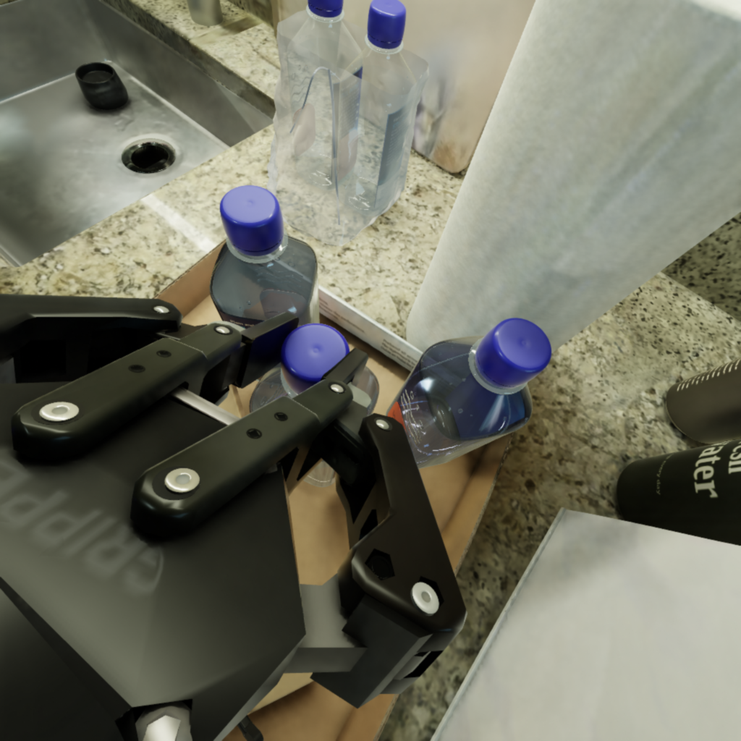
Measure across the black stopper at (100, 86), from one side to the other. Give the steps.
Physical span ≈ 7.1 cm
Edges: (83, 95), (119, 77)
Span in the image = √((119 - 83)² + (95 - 77)²) = 40 px
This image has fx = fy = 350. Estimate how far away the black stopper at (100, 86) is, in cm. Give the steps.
Distance from the camera = focal length · physical span / span in the image = 350 · 7.1 / 40 = 62.1 cm
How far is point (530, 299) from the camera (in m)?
0.209
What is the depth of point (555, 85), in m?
0.135
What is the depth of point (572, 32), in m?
0.124
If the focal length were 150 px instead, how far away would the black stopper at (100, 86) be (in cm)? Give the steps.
Distance from the camera = focal length · physical span / span in the image = 150 · 7.1 / 40 = 26.6 cm
